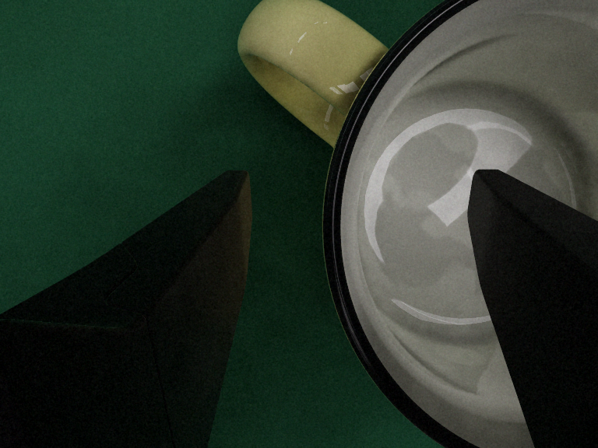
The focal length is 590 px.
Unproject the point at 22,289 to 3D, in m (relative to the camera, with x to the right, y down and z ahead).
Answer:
(-0.088, 0.021, 0.190)

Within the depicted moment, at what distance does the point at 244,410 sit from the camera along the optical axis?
0.19 metres

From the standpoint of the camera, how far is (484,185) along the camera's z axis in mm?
99

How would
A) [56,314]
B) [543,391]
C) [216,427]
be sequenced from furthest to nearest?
[216,427] → [543,391] → [56,314]

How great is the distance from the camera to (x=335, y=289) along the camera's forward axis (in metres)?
0.11

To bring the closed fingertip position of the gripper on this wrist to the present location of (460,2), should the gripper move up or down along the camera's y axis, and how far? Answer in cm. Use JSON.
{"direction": "up", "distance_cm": 3.4}

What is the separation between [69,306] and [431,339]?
0.445 ft

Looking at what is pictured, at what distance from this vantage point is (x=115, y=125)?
18.6 centimetres

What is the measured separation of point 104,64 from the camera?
186 millimetres

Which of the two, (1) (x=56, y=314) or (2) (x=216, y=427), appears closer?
(1) (x=56, y=314)

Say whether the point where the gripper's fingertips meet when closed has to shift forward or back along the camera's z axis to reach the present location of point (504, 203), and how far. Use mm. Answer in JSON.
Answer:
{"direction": "back", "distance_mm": 21}

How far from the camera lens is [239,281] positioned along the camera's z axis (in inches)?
3.88

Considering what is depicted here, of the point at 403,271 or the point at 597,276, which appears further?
the point at 403,271

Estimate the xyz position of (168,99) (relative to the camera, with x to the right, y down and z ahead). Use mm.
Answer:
(-41, -39, 187)

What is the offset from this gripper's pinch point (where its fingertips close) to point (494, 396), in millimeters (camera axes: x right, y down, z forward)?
(33, 44, 23)

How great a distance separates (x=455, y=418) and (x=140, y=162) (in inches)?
4.80

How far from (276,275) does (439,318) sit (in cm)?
5.2

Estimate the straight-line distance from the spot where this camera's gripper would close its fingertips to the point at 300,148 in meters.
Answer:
0.08

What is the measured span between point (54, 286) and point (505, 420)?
9.3 cm

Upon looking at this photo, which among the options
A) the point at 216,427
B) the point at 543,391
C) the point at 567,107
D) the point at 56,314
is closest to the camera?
the point at 56,314

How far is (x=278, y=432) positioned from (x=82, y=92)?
0.410 ft

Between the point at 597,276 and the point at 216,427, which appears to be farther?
the point at 216,427

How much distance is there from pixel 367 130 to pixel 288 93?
58 millimetres

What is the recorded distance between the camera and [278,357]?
0.624ft

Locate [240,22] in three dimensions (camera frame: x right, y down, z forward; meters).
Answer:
(-0.018, -0.064, 0.188)

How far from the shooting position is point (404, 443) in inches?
7.63

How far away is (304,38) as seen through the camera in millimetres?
116
